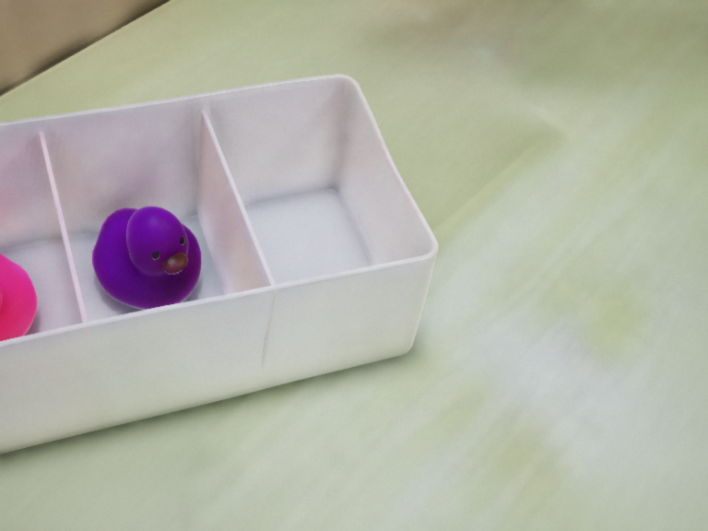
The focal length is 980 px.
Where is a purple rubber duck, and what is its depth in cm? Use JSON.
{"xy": [147, 239], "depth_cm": 42.4}
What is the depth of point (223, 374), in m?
0.419
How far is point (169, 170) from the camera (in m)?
0.469
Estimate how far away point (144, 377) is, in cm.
39.9
